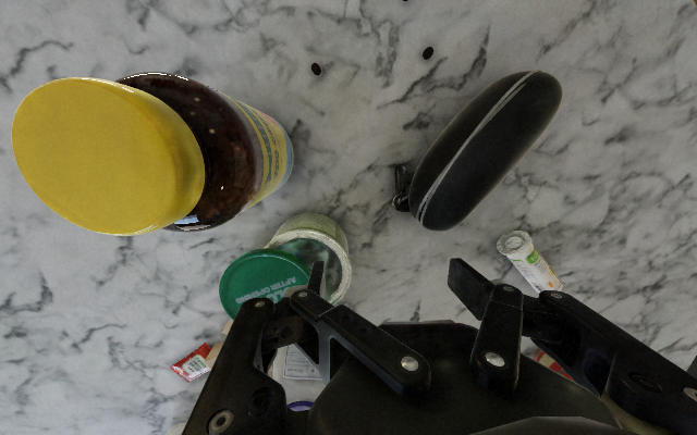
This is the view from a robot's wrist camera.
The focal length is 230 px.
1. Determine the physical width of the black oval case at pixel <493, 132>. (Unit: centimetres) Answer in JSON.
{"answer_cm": 6.4}
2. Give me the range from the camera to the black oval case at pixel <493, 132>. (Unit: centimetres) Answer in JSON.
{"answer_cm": 16.8}
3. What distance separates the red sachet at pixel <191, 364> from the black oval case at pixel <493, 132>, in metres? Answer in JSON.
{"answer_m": 0.425}
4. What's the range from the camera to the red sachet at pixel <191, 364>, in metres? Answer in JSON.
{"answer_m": 0.297}
